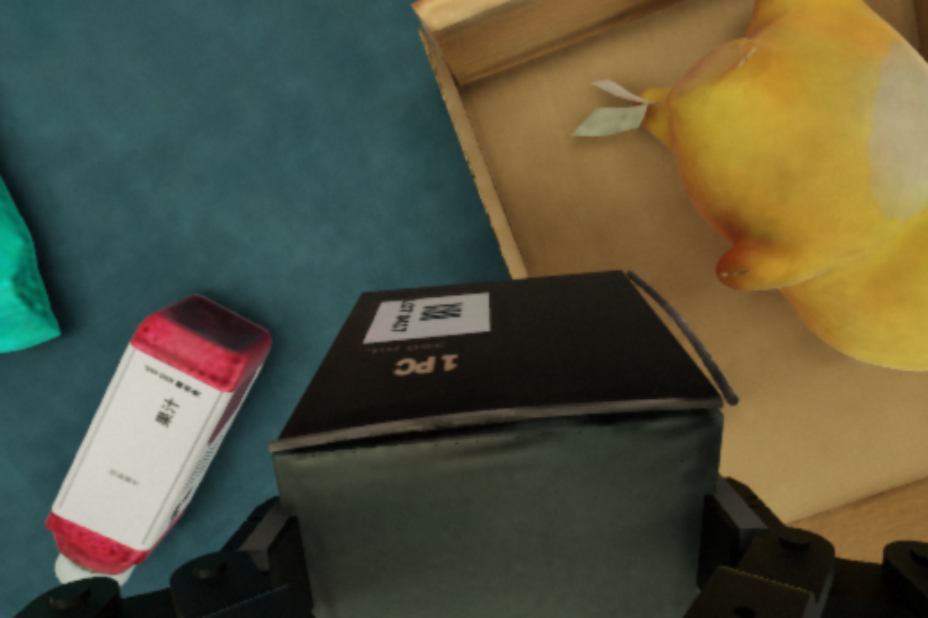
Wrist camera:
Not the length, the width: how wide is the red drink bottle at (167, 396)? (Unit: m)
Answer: 0.072 meters
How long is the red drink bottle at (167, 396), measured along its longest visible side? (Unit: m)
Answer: 0.165 meters
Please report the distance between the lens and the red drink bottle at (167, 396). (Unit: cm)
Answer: 31.0 centimeters
